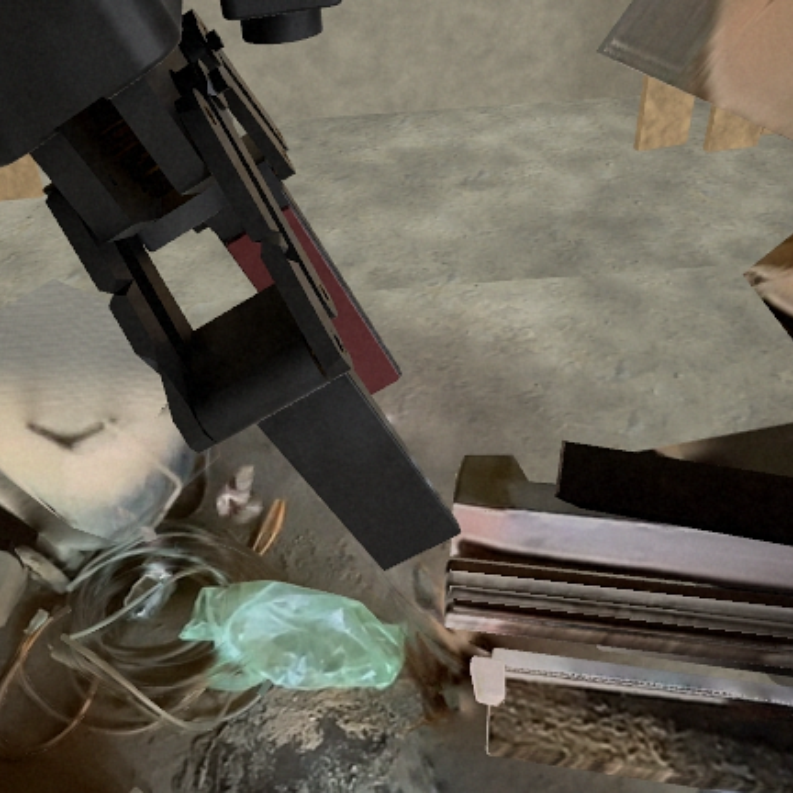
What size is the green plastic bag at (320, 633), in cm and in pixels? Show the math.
Actual size ~ 29.9 cm
Opposite edges: (223, 632), (392, 635)
Size in the image = sqrt((392 - 223)**2 + (635 - 632)**2) = 169 px
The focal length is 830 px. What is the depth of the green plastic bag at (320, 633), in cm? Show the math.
Depth = focal length * actual size / size in the image = 830 * 29.9 / 169 = 146.8 cm
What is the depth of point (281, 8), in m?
0.16
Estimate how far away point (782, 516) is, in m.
0.33
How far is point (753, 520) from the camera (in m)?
0.32
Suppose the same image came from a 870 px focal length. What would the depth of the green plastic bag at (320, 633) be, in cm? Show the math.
Depth = focal length * actual size / size in the image = 870 * 29.9 / 169 = 153.9 cm
